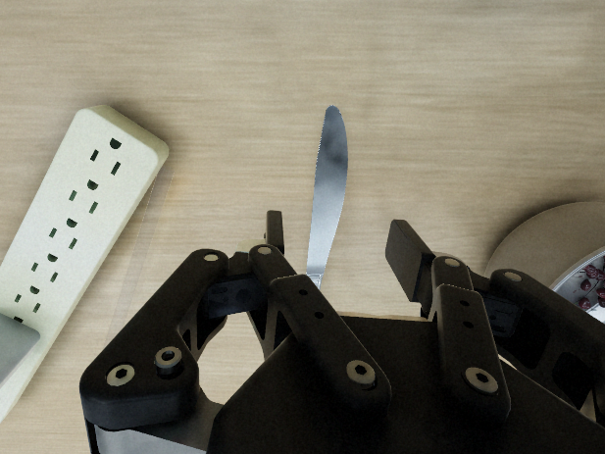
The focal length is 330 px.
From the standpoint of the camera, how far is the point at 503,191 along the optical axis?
0.730 feet

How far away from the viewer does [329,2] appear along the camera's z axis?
0.16 meters

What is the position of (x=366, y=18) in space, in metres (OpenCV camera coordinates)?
(0.033, -0.114, 0.169)

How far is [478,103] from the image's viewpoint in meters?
0.20

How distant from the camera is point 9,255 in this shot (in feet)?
0.63

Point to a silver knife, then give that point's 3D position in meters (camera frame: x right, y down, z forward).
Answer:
[325, 177], at (0.012, -0.033, 0.207)

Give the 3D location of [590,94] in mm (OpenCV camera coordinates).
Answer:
(164, -79, 198)

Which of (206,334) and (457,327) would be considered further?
(206,334)

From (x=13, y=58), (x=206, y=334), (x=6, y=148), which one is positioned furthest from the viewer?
(x=6, y=148)

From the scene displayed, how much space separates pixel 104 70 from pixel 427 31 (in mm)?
182

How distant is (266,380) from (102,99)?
0.602 feet

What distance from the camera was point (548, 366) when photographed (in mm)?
112

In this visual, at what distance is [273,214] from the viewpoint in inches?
6.09

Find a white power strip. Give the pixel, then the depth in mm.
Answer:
(82, 196), 180 mm

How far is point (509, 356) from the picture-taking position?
125mm

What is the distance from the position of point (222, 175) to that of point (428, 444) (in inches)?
6.68

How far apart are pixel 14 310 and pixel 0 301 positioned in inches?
0.40

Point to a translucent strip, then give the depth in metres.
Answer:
(145, 241), 0.213 metres

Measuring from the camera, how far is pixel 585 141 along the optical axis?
211 mm

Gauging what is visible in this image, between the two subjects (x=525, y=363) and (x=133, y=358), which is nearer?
(x=133, y=358)
